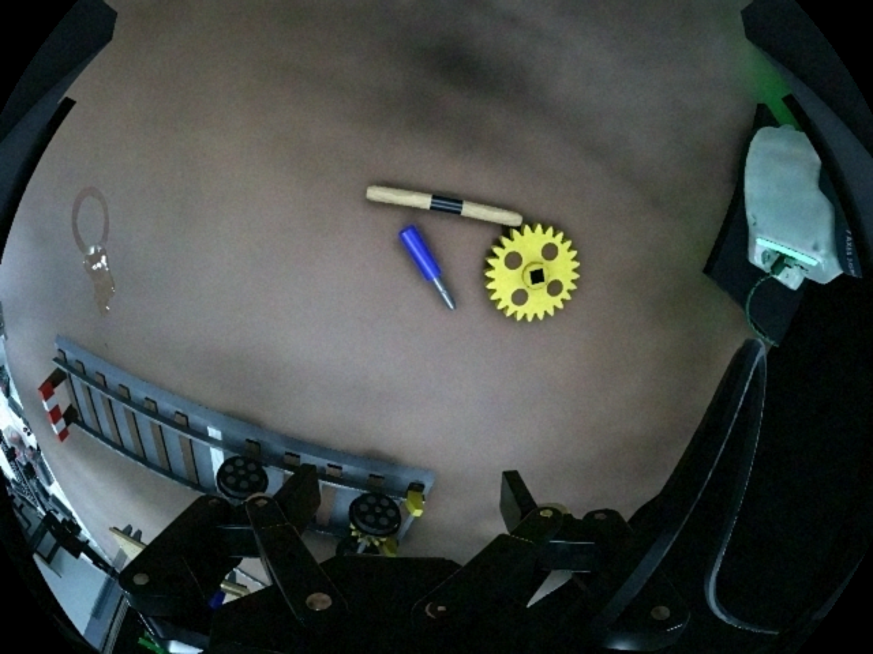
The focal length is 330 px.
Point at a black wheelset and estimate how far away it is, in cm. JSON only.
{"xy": [239, 484], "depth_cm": 24.8}
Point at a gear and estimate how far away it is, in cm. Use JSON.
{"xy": [553, 271], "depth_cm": 23.8}
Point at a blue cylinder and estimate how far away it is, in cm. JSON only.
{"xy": [423, 258], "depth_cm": 22.7}
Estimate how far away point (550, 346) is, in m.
0.28
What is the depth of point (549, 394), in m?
0.30
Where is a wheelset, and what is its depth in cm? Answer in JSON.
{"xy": [378, 511], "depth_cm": 28.4}
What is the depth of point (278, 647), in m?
0.04
